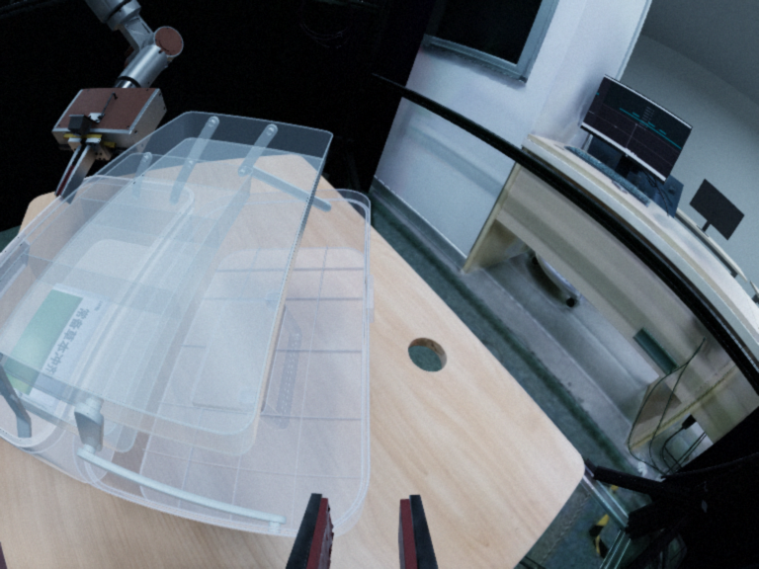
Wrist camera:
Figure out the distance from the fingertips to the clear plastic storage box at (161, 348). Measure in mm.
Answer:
108mm
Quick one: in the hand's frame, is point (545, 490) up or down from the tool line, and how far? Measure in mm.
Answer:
170mm down
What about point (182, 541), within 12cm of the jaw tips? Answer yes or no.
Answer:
no
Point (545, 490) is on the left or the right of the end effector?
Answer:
right
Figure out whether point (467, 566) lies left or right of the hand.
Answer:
right
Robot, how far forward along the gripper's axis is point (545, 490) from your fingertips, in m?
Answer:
0.175m
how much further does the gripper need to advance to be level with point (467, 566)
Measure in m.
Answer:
0.102m
